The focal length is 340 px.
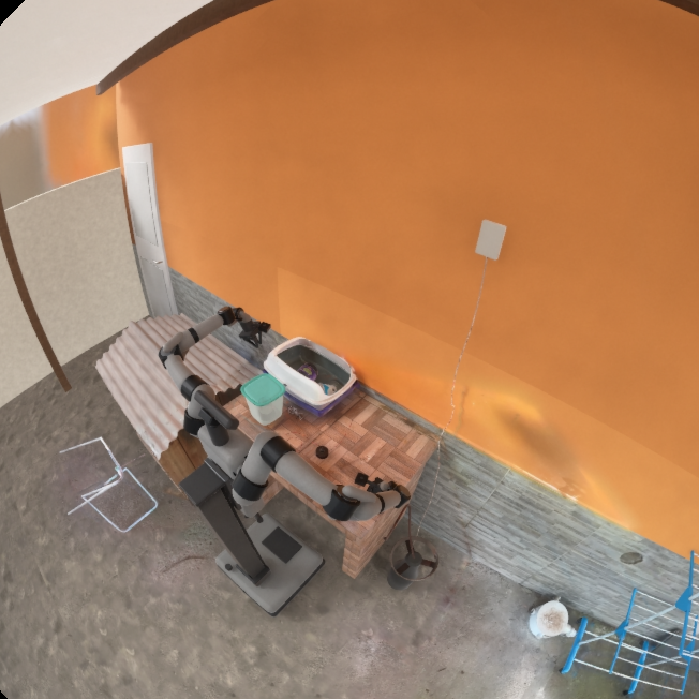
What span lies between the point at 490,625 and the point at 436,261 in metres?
2.082

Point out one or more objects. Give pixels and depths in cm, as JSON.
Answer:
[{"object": "green container lid", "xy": [256, 386], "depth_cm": 149.2}]

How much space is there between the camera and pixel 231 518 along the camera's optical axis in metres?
1.099

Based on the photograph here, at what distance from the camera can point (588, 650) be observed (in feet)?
3.879

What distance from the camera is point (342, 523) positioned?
1.179m

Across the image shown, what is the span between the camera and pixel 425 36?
749 millimetres

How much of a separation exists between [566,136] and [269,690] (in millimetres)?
2702

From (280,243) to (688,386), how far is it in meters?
1.823

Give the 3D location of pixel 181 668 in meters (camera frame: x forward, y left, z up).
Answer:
(1.168, 0.997, -1.797)

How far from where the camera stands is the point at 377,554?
1.887 meters

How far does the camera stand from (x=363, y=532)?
115.4cm

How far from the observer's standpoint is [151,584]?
1.553 meters

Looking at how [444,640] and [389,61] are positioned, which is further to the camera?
[444,640]

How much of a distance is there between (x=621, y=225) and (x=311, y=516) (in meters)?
2.260

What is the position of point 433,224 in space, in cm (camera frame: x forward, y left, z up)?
(109.0, -28.3, 42.9)

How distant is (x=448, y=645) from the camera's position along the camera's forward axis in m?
1.391

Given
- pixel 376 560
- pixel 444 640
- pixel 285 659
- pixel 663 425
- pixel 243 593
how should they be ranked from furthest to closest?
pixel 376 560 > pixel 243 593 > pixel 444 640 > pixel 285 659 > pixel 663 425

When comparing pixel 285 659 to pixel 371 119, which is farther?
pixel 285 659
